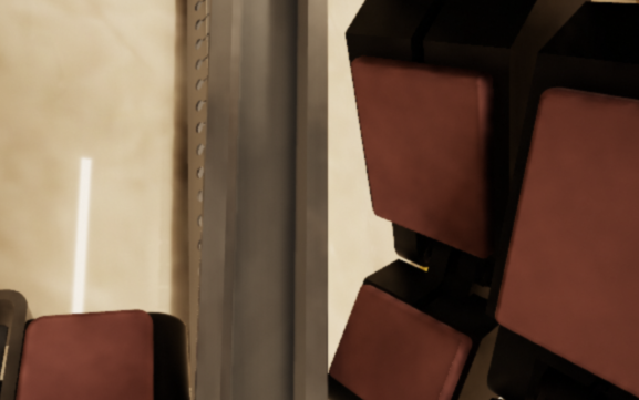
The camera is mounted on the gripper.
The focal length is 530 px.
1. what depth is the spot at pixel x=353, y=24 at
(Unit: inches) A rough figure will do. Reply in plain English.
It's roughly 3 in from the lens.
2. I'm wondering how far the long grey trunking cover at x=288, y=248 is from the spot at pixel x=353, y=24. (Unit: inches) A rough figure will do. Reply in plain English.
I'd say 2 in.
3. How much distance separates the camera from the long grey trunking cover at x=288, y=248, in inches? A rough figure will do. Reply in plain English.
Depth: 4 in.
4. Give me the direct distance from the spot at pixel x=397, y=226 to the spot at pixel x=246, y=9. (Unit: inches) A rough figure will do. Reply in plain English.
Around 2 in, point to point.
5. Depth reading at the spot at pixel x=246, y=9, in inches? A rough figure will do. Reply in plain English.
4 in, roughly.
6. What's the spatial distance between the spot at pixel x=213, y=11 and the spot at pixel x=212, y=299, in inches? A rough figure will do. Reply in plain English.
~2 in
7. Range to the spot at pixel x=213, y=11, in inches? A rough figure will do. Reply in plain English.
Approximately 4 in.
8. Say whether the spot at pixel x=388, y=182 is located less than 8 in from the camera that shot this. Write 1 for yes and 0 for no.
1
